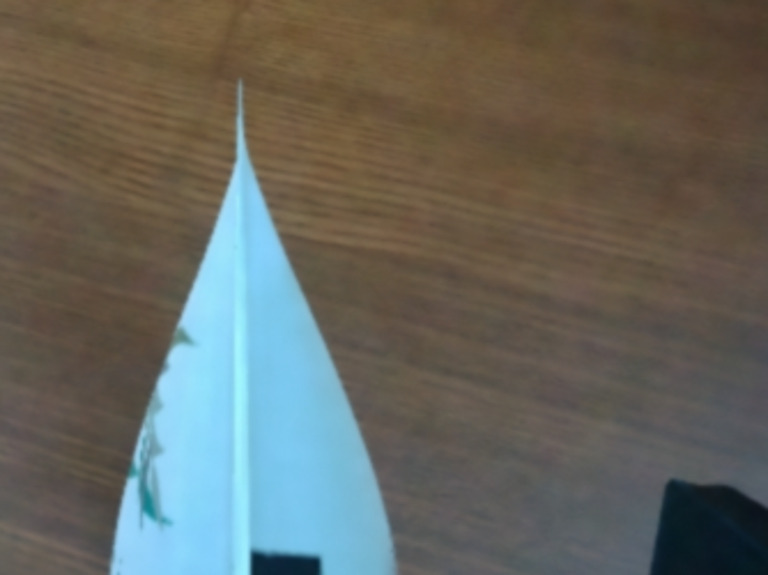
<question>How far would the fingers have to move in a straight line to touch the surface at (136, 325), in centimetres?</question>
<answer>20.3</answer>
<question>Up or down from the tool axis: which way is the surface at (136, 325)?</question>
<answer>down</answer>
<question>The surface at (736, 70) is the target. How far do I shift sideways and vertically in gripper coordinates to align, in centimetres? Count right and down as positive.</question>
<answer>(14.5, 4.1)</answer>
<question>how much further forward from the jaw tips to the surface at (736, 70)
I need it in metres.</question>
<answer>0.238</answer>
